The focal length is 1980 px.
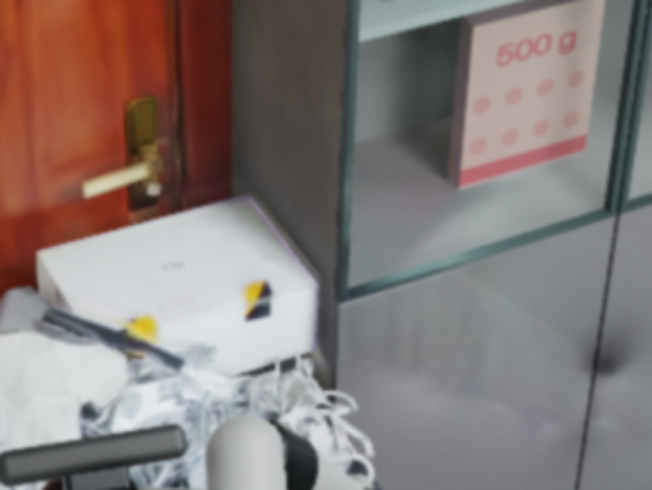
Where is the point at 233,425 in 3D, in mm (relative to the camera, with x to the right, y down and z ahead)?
(-95, 185, 2042)

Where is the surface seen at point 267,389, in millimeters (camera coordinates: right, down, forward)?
(-82, 203, 2796)

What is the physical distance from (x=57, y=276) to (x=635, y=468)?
1132mm

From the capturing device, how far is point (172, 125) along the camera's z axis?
9.647ft

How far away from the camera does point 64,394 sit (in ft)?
8.60

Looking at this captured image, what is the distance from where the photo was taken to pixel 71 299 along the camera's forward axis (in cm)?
280.2

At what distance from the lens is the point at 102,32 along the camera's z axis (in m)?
2.79

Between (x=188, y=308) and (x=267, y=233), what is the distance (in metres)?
0.20

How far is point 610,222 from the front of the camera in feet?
9.84

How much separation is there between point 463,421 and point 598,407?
28.0 cm

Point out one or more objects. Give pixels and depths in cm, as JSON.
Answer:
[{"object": "brass door handle", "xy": [141, 111], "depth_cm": 288.7}, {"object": "white cardboard box", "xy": [197, 276], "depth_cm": 285.1}, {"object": "dark grey strip", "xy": [73, 324], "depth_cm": 273.3}]

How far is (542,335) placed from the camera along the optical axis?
3.08 metres

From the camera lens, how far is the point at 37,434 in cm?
258.6

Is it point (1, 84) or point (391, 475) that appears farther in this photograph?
point (391, 475)

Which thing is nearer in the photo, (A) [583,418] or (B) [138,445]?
(B) [138,445]

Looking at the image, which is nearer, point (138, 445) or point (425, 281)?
point (138, 445)

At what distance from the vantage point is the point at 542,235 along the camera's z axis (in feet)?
9.64

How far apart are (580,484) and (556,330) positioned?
1.294ft
